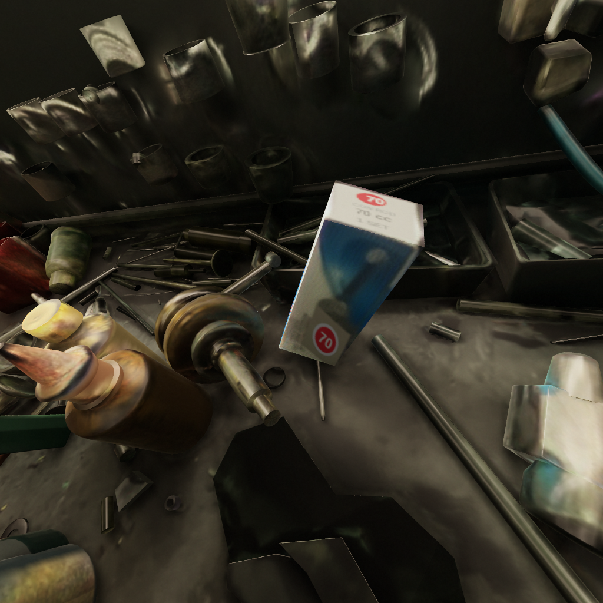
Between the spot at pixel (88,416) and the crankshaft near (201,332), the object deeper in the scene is the crankshaft near (201,332).
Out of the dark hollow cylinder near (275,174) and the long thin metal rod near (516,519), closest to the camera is the long thin metal rod.
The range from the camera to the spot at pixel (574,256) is 206mm.
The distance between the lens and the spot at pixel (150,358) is 175mm.
